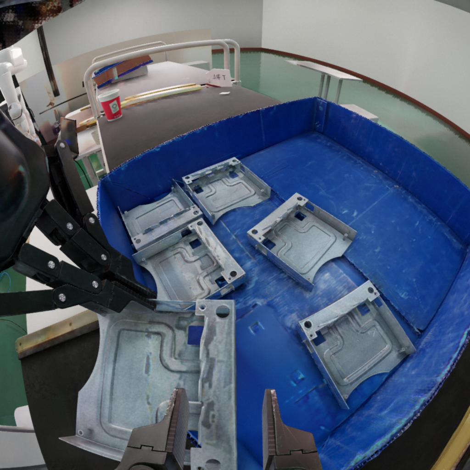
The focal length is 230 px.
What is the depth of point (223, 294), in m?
0.275
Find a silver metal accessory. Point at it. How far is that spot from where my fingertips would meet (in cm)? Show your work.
Where the fingertips would meet: at (224, 397), depth ≈ 9.1 cm
Silver metal accessory: at (248, 190), depth ≈ 39.4 cm
Forward = object depth − fingertip depth = 39.4 − 9.1 = 30.3 cm
Right of the fingertips ≈ 2.8 cm
Down from the fingertips ≈ -15.3 cm
Straight-line distance = √(forward² + right² + down²) = √(30.3² + 2.8² + (-15.3)²) = 34.1 cm
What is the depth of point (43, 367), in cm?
35.9
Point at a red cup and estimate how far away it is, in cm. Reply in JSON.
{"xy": [112, 97], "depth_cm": 65.0}
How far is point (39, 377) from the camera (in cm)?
34.1
